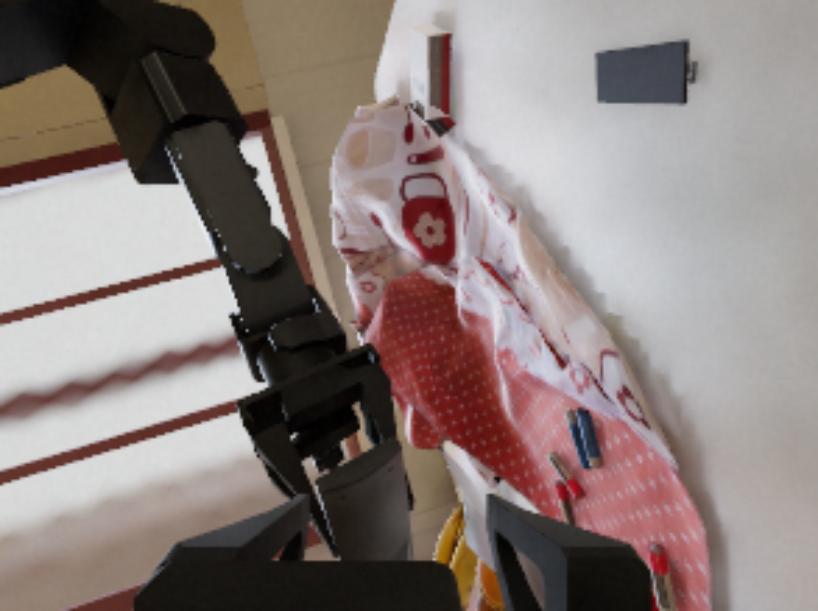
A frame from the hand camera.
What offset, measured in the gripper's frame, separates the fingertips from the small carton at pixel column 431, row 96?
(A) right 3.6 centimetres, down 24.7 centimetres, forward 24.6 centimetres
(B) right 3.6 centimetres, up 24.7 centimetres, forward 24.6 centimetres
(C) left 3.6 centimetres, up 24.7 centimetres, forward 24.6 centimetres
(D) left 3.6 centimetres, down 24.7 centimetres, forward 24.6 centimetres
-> B
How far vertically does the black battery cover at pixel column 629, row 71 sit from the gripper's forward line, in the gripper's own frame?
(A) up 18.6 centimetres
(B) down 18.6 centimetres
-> A
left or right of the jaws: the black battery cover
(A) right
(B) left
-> A
